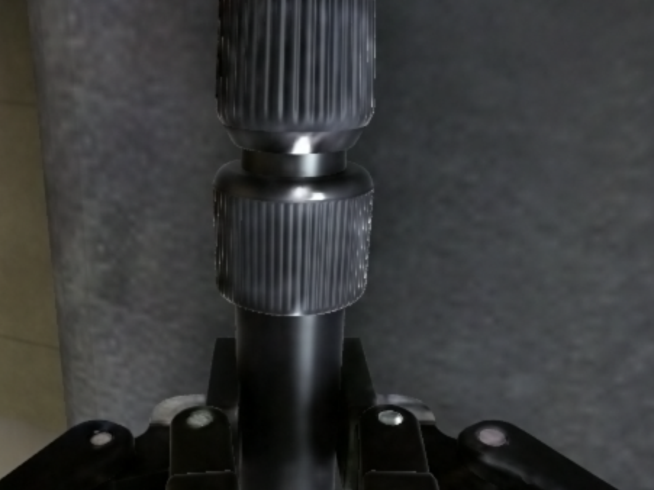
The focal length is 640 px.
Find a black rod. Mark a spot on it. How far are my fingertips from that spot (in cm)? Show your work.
Where the fingertips would meet: pixel (286, 367), depth ≈ 17.3 cm
Black rod: pixel (280, 25), depth ≈ 10.9 cm
Ahead = object depth - fingertip depth = 10.9 - 17.3 = -6.4 cm
Right of the fingertips ≈ -0.3 cm
Down from the fingertips ≈ -6.4 cm
Distance = √(ahead² + right² + down²) = √((-6.4)² + (-0.3)² + (-6.4)²) = 9.1 cm
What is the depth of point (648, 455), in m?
0.174
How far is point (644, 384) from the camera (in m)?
0.167
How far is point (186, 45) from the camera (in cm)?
16.5
